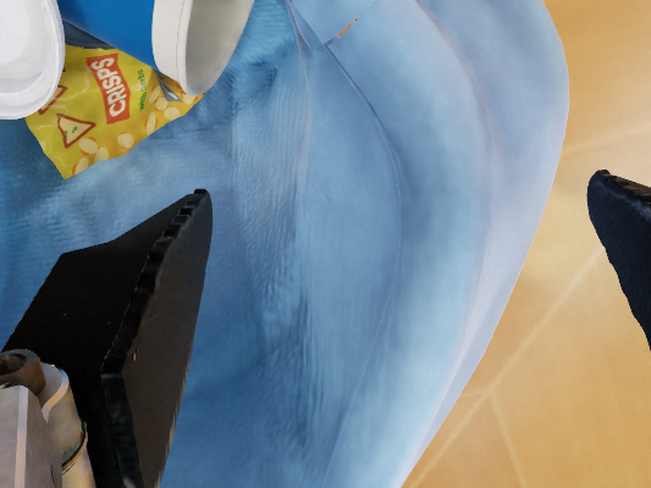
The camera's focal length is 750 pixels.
[request] which of point (61, 314) and point (463, 330) does the camera see from farther away
[reply] point (463, 330)
[request] please estimate depth for point (231, 181)
Use centimetres. No need to be exact.
[reply] 31 cm
[request] Estimate the real-world distance between point (358, 466) and point (61, 314). Use centimetres. No need to be exact.
[reply] 6 cm
[request] Along the viewing direction, how far away is point (163, 199), in centimetres? No need to be exact.
[reply] 33 cm
[request] point (210, 431) or point (192, 315) nearer to camera
[reply] point (192, 315)
[request] does point (358, 466) exceed 6 cm in distance from the camera
[reply] yes
